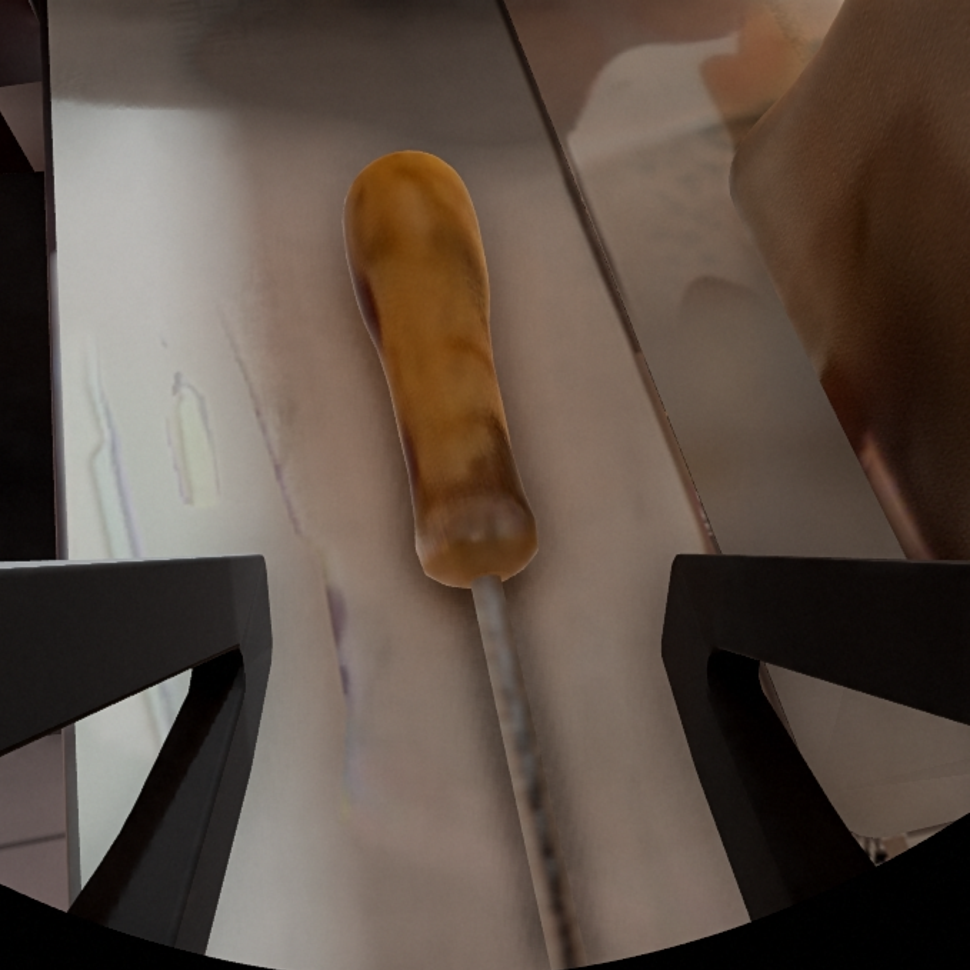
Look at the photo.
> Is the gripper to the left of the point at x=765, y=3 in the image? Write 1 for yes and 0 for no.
1
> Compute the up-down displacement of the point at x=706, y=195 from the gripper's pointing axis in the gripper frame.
Go 54 mm up.
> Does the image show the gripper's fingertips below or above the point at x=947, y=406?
The gripper's fingertips appear below the point at x=947, y=406 in the image.
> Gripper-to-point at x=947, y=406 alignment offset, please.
78 mm to the right and 19 mm up.
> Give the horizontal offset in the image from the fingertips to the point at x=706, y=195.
Estimate: 56 mm to the right.
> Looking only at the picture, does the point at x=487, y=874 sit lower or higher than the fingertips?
In the picture, the point at x=487, y=874 appears lower than the fingertips.
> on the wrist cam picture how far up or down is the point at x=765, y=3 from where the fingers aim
Approximately 100 mm up.
